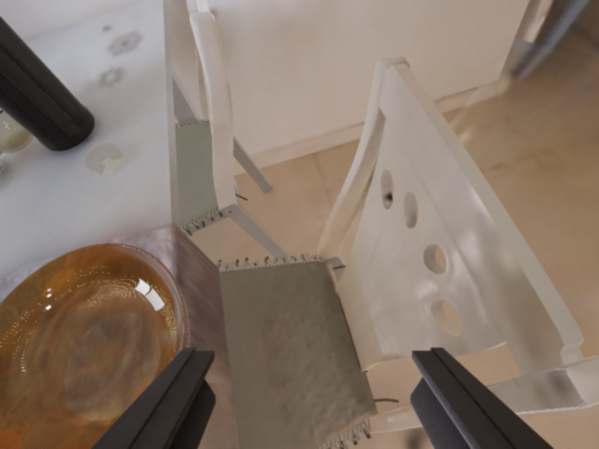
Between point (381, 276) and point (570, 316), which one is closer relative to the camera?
point (570, 316)

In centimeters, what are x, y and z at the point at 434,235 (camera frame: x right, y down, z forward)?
(14.3, 1.2, 36.5)

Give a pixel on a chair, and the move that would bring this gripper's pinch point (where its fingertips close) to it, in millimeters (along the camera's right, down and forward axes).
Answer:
(205, 157), offset (-281, -255, 862)

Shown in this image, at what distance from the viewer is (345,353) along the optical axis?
68.2 cm

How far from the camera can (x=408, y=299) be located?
44.8cm

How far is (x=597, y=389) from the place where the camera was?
216 millimetres

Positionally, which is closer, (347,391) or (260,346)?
(347,391)

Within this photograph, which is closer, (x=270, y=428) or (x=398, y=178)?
(x=398, y=178)

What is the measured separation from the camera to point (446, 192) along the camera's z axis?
12.67 inches

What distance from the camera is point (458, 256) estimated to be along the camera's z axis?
32.5 centimetres

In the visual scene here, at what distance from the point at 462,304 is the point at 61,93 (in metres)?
0.713

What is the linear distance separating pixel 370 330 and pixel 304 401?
0.203 metres

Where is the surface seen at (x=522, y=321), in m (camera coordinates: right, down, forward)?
(0.164, 0.071, 0.252)

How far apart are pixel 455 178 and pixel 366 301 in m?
0.327

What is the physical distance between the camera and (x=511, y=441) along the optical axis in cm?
8.2

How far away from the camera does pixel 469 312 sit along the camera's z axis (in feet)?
1.065

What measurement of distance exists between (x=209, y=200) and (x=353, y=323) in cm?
50.8

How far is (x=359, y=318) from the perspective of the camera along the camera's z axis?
627 millimetres

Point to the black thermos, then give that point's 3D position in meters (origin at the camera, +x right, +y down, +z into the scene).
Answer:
(23,75), at (-0.434, -0.235, 0.541)
